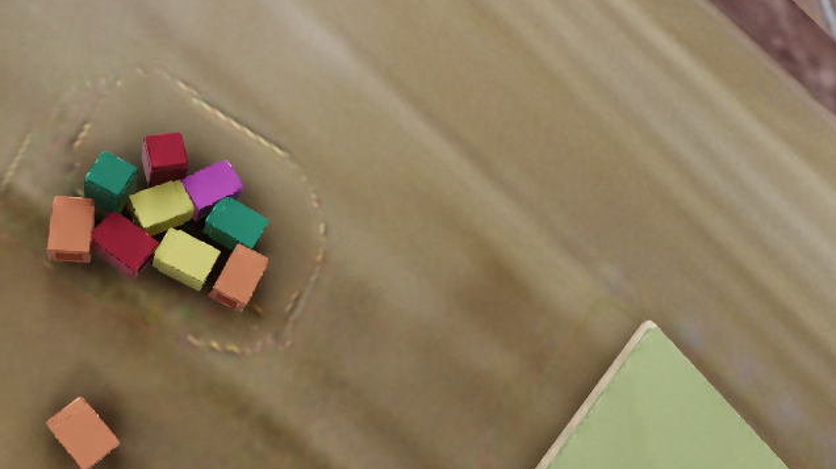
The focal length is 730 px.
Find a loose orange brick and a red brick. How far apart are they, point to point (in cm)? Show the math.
Loose orange brick: at (76, 213), depth ≈ 14.4 cm
Red brick: at (124, 247), depth ≈ 14.5 cm
Offset in the image plane ≈ 1.1 cm
Depth offset = 14.5 − 14.4 = 0.1 cm
Straight-line distance = √(offset in the image plane² + depth offset²) = √(1.1² + 0.1²) = 1.1 cm
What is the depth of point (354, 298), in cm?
16.7
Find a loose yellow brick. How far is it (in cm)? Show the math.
Pixel: (153, 208)
Edges: (131, 219), (189, 197)
Apparent span = √((189 − 131)² + (219 − 197)²) = 62 px
Actual span ≈ 1.3 cm
Distance from the camera = focal length × actual span / apparent span = 730 × 1.3 / 62 = 15.3 cm
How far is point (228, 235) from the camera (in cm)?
15.3
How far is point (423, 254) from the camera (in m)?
0.177
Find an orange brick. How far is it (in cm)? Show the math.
Pixel: (92, 443)
Edges: (63, 409), (102, 457)
Apparent span = √((102 − 63)² + (457 − 409)²) = 62 px
Actual span ≈ 1.1 cm
Distance from the camera = focal length × actual span / apparent span = 730 × 1.1 / 62 = 13.0 cm
